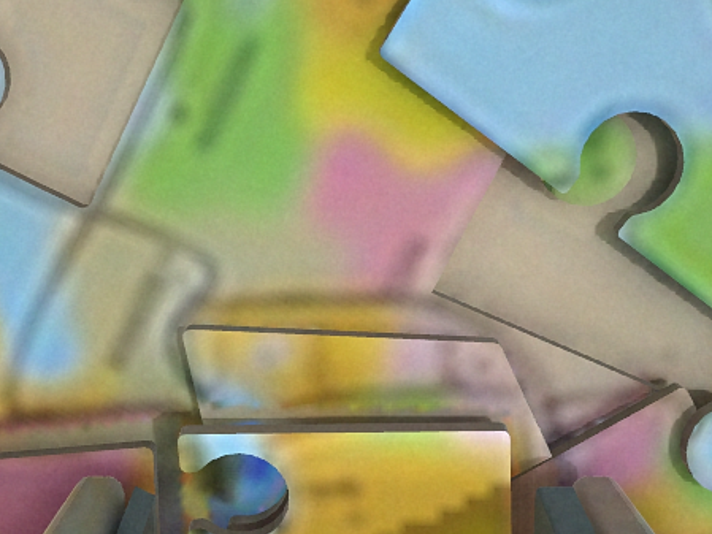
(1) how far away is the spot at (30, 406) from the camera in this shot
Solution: 11.3 centimetres from the camera.
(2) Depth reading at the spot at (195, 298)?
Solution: That's 11.1 centimetres.
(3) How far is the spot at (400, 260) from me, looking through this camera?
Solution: Estimated at 11.0 centimetres.
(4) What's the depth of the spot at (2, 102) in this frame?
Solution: Close to 10.8 centimetres.
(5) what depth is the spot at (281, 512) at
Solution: Estimated at 11.3 centimetres.
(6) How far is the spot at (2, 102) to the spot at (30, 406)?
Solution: Just about 2.7 centimetres.
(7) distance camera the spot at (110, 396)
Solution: Around 11.3 centimetres.
